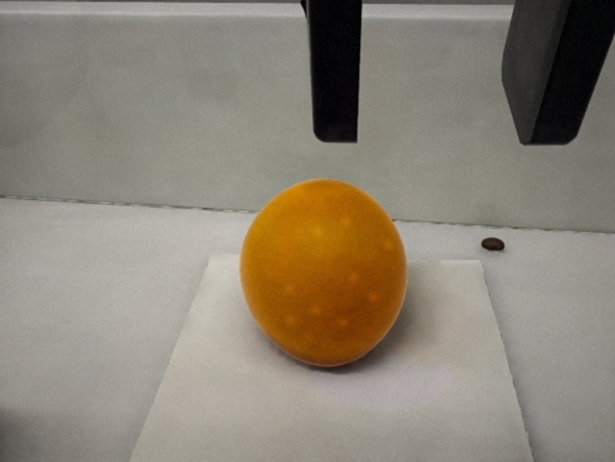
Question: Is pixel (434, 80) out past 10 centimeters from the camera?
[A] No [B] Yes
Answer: [B] Yes

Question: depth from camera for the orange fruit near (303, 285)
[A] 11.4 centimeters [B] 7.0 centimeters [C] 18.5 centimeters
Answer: [C] 18.5 centimeters

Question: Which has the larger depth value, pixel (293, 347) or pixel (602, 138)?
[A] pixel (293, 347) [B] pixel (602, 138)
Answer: [B] pixel (602, 138)

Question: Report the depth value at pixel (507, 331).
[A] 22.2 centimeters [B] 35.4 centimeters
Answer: [A] 22.2 centimeters

